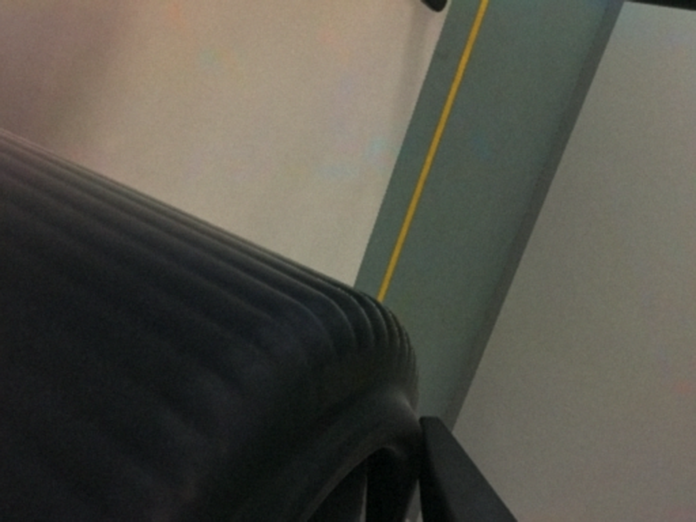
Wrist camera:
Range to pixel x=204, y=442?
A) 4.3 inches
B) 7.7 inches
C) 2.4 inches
C
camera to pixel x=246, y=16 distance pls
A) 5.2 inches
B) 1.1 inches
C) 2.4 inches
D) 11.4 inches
D
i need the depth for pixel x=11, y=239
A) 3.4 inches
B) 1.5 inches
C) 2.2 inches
A
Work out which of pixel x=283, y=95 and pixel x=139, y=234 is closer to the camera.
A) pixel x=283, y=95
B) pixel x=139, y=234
B
